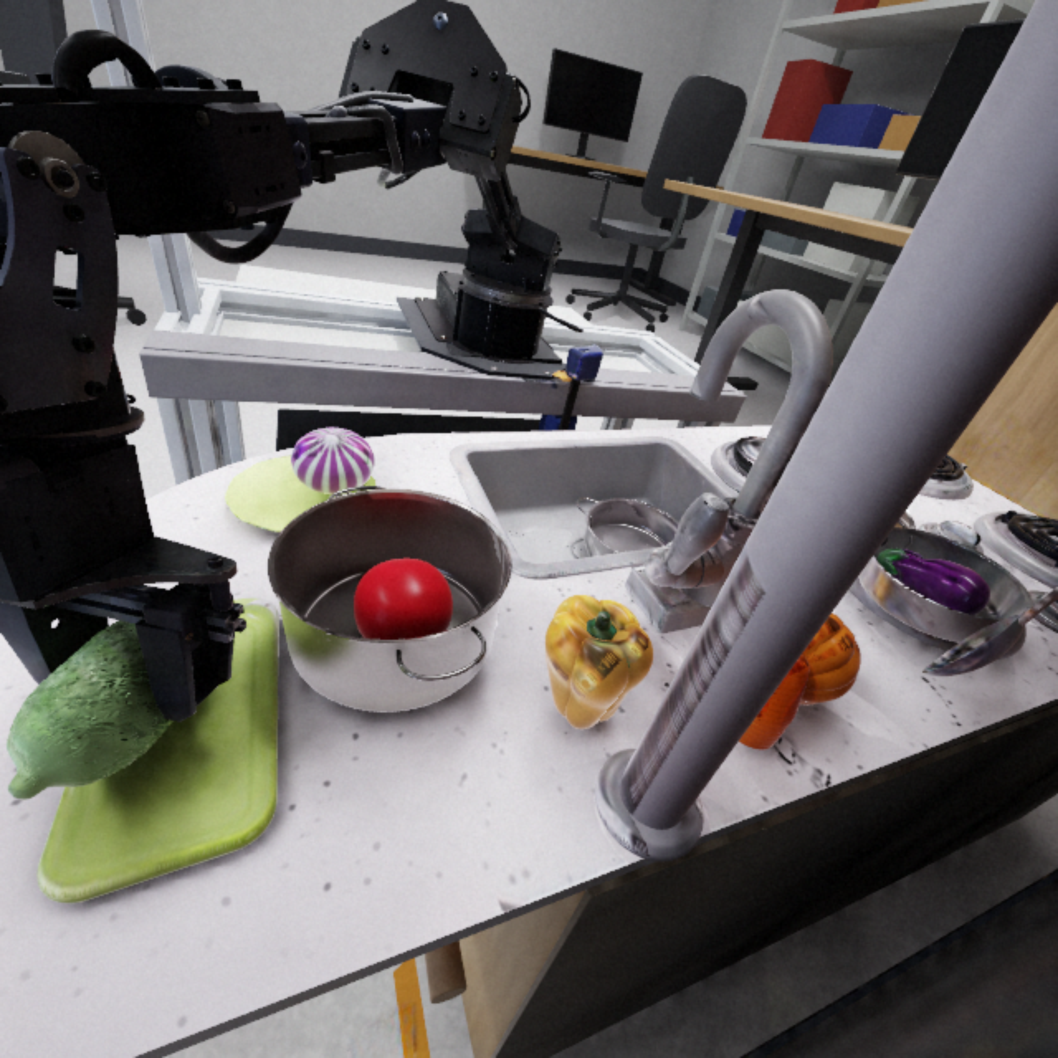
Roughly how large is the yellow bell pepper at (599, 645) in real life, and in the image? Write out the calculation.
Physical span ≈ 5.7 cm
Edge pixels: (599, 600), (599, 720)
Apparent span = 720 - 600 = 120 px
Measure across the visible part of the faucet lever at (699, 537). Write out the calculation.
Physical span ≈ 2.1 cm
Edge pixels: (677, 526), (713, 544)
Apparent span = √((713 - 677)² + (544 - 526)²) = 40 px
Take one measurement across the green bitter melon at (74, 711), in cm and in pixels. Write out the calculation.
Physical span ≈ 4.1 cm
Edge pixels: (46, 678), (123, 768)
Apparent span = √((123 - 46)² + (768 - 678)²) = 118 px
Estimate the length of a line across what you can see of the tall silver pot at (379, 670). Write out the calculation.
Physical span ≈ 10.9 cm
Edge pixels: (268, 566), (495, 628)
Apparent span = √((495 - 268)² + (628 - 566)²) = 235 px
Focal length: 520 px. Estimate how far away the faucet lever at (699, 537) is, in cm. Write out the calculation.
Depth = focal length · physical span / apparent span = 520 · 2.1 / 40 = 27.3 cm
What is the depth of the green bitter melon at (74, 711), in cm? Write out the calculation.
Depth = focal length · physical span / apparent span = 520 · 4.1 / 118 = 18.1 cm
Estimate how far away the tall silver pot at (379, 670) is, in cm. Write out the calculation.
Depth = focal length · physical span / apparent span = 520 · 10.9 / 235 = 24.1 cm
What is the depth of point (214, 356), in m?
0.459
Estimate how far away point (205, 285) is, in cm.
60.4
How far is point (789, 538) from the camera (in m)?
0.138
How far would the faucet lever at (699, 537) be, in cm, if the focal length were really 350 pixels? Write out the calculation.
Depth = focal length · physical span / apparent span = 350 · 2.1 / 40 = 18.4 cm
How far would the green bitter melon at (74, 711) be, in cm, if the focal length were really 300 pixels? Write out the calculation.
Depth = focal length · physical span / apparent span = 300 · 4.1 / 118 = 10.4 cm
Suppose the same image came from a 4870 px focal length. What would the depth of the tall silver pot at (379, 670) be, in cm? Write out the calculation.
Depth = focal length · physical span / apparent span = 4870 · 10.9 / 235 = 225.9 cm
